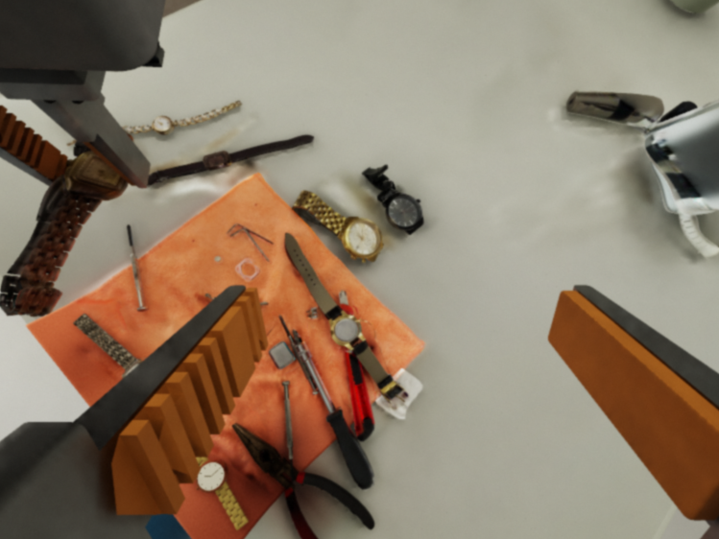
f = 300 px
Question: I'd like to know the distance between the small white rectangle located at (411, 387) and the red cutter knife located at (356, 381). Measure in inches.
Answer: The red cutter knife located at (356, 381) lies at a distance from the small white rectangle located at (411, 387) of about 2.5 in.

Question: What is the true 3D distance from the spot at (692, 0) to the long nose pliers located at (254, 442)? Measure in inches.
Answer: A straight line from the spot at (692, 0) to the long nose pliers located at (254, 442) would be 38.4 in long.

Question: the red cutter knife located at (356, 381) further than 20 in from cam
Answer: no

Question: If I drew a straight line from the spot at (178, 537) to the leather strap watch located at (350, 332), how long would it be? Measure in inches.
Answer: The spot at (178, 537) and the leather strap watch located at (350, 332) sit about 19.2 in from each other.

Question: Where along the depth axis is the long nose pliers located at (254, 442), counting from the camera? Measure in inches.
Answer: Looking through the camera, the long nose pliers located at (254, 442) is about 11.9 in away.

